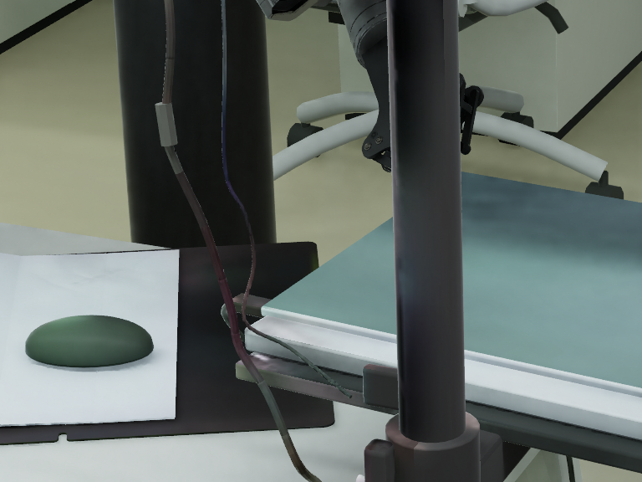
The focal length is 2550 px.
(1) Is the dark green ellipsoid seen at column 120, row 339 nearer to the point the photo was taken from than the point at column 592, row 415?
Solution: No
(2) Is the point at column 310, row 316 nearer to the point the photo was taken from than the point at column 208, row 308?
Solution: Yes
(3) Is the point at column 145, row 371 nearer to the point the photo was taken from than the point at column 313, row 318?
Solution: No
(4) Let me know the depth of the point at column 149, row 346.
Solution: 6.1 feet.
